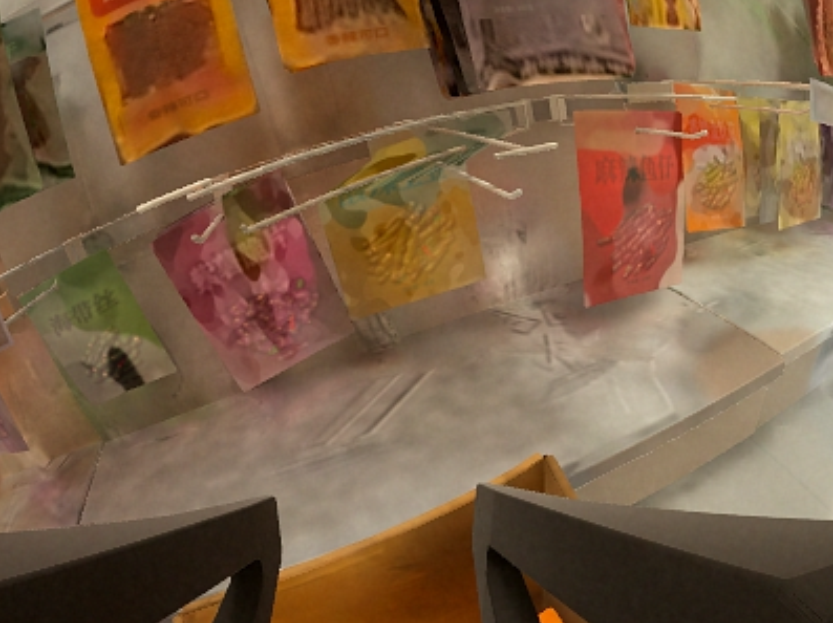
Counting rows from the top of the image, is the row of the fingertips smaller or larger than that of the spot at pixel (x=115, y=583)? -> Smaller
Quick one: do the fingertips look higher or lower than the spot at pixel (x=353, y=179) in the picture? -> Lower
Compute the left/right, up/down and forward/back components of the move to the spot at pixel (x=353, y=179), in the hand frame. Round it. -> Left 4 centimetres, up 14 centimetres, forward 40 centimetres
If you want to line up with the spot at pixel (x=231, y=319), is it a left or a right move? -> Left
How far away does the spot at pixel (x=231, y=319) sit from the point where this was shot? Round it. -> Around 47 centimetres
